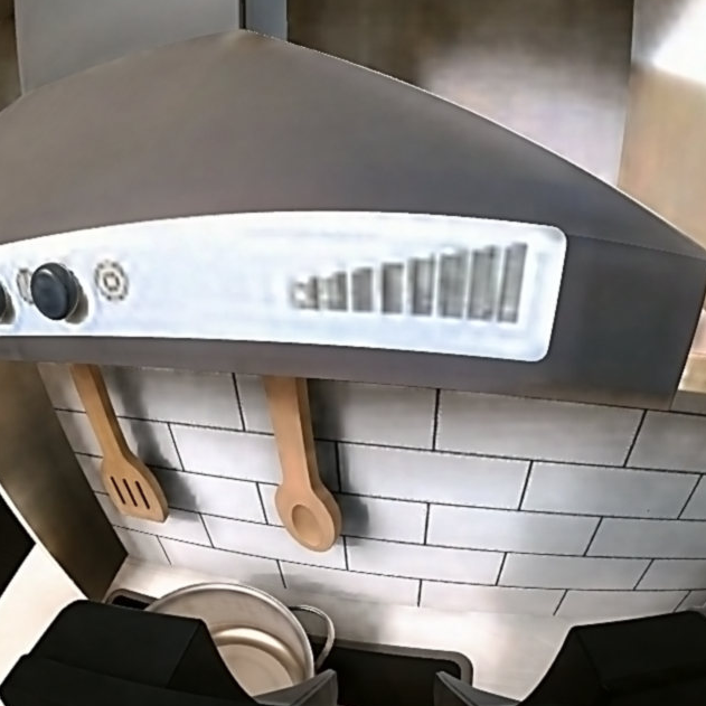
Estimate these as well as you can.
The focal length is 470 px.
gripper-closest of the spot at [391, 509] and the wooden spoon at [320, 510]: The wooden spoon at [320, 510]
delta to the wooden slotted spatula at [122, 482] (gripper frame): Left by 15.8 cm, then up by 1.2 cm, then forward by 11.8 cm
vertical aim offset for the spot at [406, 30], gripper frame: Up by 21.8 cm
